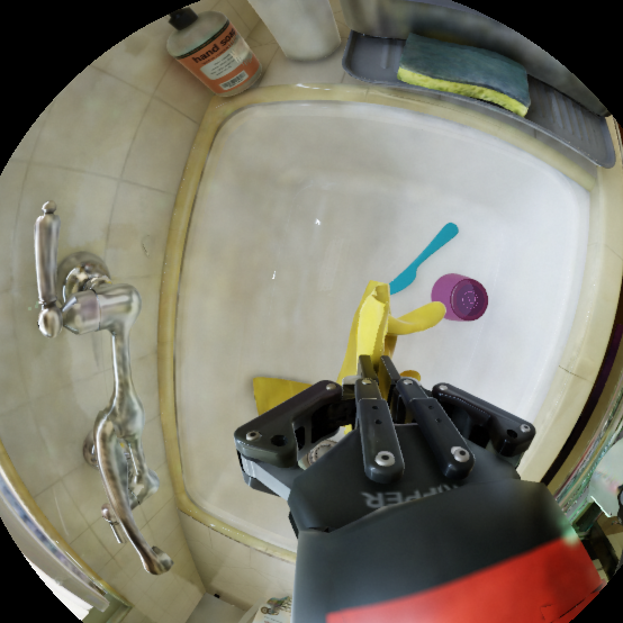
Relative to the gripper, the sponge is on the right.
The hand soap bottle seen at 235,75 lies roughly 35.9 cm from the fingertips.
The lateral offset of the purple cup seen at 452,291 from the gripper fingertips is 13.0 cm to the right.
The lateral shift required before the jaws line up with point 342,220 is 0.8 cm to the left.
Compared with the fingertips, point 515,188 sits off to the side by 22.4 cm to the right.
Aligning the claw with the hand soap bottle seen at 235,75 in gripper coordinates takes 13.8 cm to the left and 31.4 cm up.
